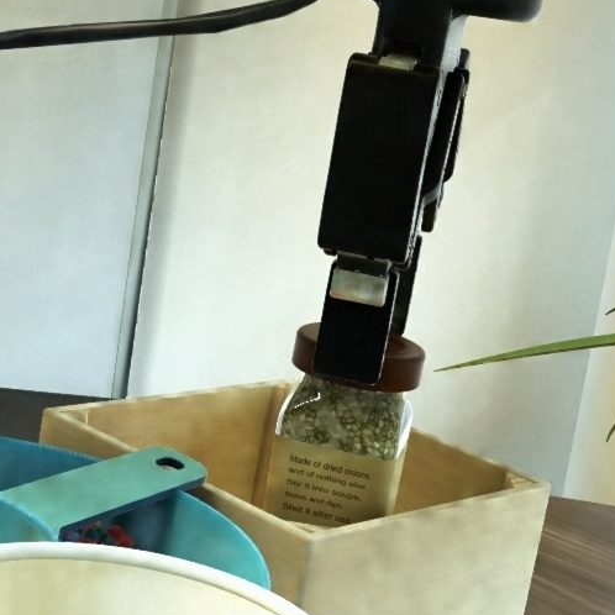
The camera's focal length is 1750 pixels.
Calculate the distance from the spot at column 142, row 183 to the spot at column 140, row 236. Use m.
0.06 m

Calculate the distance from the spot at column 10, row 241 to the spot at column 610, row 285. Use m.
0.74 m

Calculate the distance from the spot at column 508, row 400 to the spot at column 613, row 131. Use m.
0.36 m

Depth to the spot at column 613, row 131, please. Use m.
2.15 m

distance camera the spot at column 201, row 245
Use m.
2.08 m

